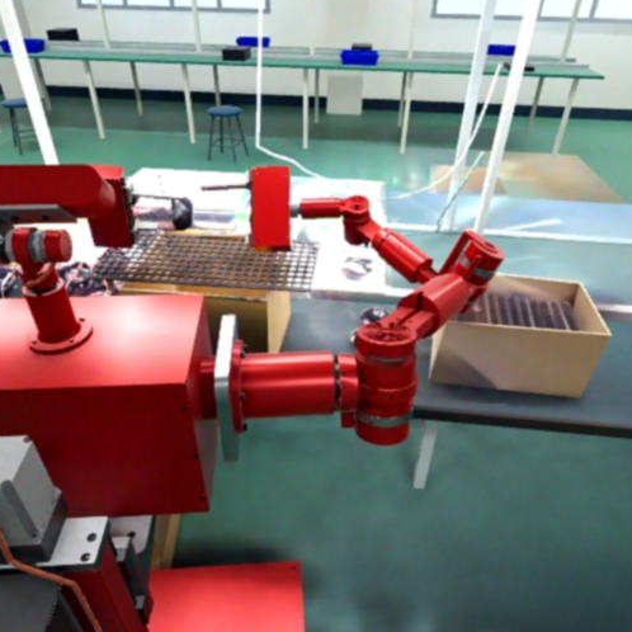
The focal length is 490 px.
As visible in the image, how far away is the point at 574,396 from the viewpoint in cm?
107.8

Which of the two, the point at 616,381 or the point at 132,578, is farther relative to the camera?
the point at 616,381

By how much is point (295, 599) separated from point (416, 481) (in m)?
0.698

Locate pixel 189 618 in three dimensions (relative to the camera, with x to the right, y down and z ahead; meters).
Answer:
(-0.305, 0.731, 1.191)

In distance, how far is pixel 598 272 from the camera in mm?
1479

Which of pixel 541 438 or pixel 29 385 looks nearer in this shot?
pixel 29 385

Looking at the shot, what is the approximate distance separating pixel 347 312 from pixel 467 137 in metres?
0.670

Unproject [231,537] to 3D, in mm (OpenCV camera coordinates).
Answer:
(-280, 735, 1636)

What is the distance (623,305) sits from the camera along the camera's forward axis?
4.378 feet

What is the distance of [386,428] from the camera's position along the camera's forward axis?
0.622 metres

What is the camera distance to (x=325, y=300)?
4.521 feet

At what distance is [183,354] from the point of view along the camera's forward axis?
21.20 inches

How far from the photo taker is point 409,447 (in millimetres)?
1957

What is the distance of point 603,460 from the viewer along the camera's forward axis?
192.1 cm

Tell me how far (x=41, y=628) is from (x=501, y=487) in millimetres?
1702

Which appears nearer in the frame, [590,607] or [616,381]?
[616,381]

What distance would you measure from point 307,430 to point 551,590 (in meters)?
0.983
